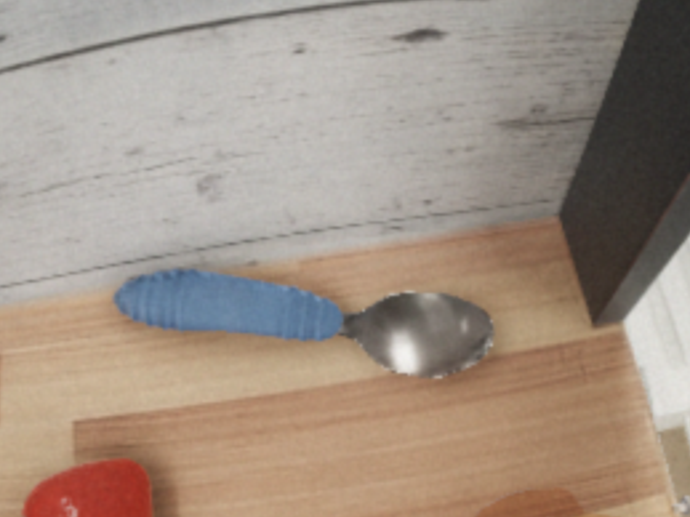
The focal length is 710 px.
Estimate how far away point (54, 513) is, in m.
0.181
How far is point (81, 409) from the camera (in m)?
0.233
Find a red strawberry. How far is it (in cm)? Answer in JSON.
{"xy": [91, 515], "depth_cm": 18.5}
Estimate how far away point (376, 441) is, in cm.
23.1
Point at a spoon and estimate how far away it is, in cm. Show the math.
Position in the image: (243, 302)
Edge pixels: (115, 305), (492, 341)
Size in pixels = √((492 - 115)² + (341 - 305)²) = 379 px
Real size ≈ 13.4 cm
Distance = focal length × real size / size in pixels = 710 × 13.4 / 379 = 25.1 cm
